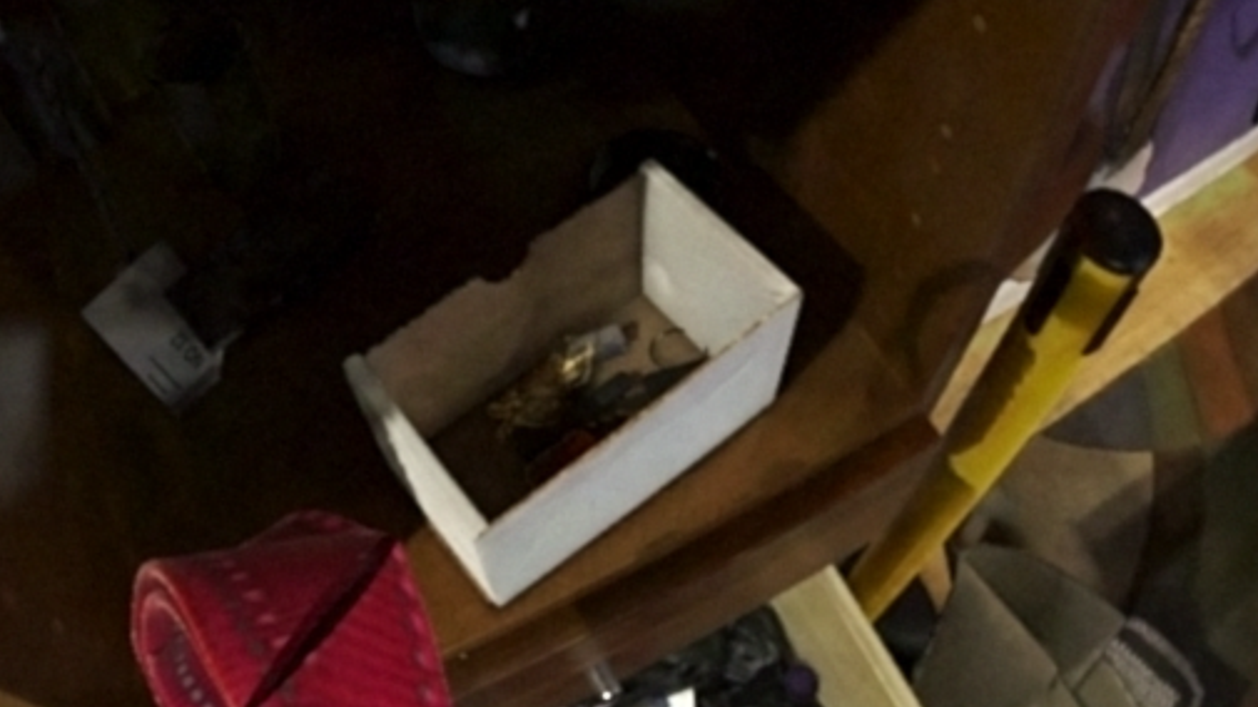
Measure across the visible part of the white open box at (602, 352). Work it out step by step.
Physical size ~ 15.0 cm
Opposite edges: (408, 493), (749, 246)
Size in pixels = sqrt((749 - 408)**2 + (493 - 246)**2) = 421 px
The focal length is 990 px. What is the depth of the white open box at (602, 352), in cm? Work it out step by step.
Depth = focal length * physical size / size in pixels = 990 * 15.0 / 421 = 35.3 cm
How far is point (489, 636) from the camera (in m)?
0.375
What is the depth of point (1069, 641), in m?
1.190
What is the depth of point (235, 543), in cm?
40.1
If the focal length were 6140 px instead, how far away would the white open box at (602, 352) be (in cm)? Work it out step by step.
Depth = focal length * physical size / size in pixels = 6140 * 15.0 / 421 = 218.8 cm
